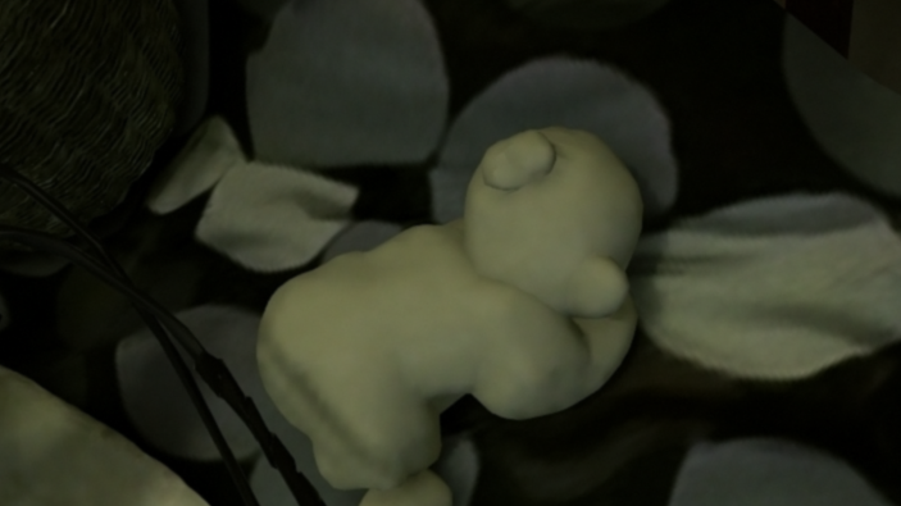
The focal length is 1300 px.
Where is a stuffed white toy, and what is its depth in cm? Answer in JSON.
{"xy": [538, 223], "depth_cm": 47.7}
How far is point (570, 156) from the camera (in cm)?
48.1
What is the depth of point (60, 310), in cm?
66.3
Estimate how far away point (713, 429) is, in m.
0.534
